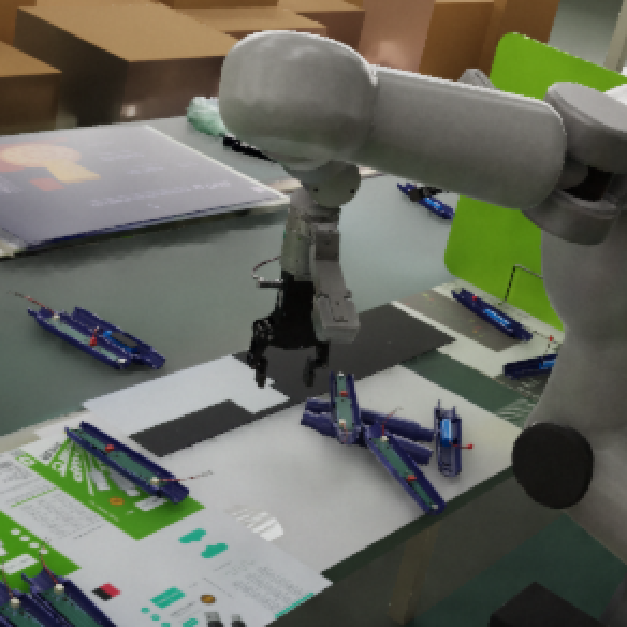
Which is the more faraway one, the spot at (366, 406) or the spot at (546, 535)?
the spot at (546, 535)
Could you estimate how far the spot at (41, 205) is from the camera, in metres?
1.95 metres
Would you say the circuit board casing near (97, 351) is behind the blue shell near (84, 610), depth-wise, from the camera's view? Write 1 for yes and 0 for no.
1
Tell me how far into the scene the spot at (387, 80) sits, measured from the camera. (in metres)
1.05 metres
